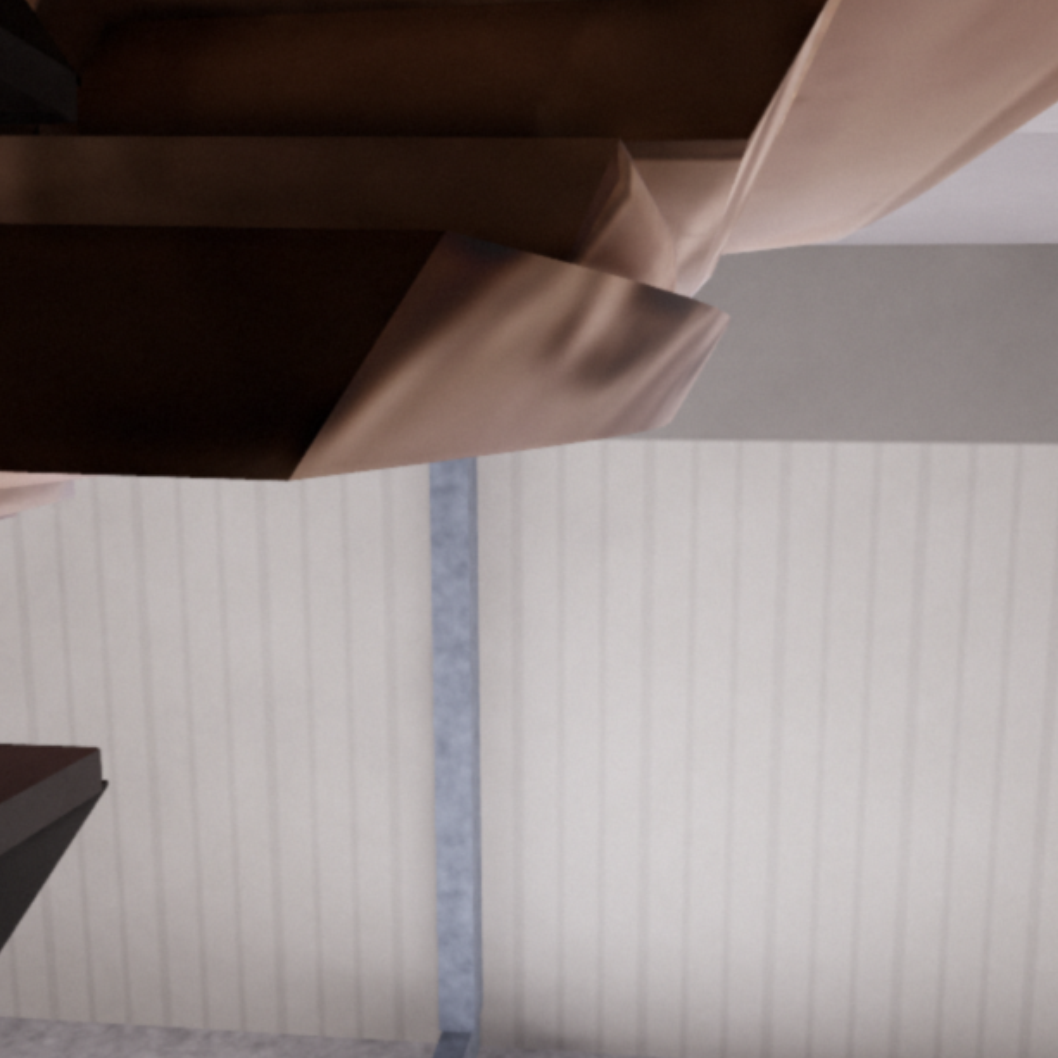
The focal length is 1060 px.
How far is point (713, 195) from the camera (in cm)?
21.7
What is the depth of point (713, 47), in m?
0.162
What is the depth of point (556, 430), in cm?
12.9
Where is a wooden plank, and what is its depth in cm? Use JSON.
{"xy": [444, 318], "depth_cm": 8.8}
